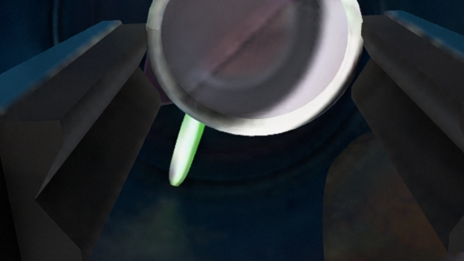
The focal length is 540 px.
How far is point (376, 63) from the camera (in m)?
0.124
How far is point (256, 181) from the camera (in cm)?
30.2
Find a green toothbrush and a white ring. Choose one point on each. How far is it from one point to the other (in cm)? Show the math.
Green toothbrush: pixel (184, 160), depth ≈ 28.7 cm
White ring: pixel (290, 46), depth ≈ 12.3 cm
Difference in the image plane ≈ 6.3 cm
Depth difference = 28.7 − 12.3 = 16.4 cm
Total distance = √(difference in the image plane² + depth difference²) = √(6.3² + 16.4²) = 17.6 cm
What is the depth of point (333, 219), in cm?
24.1
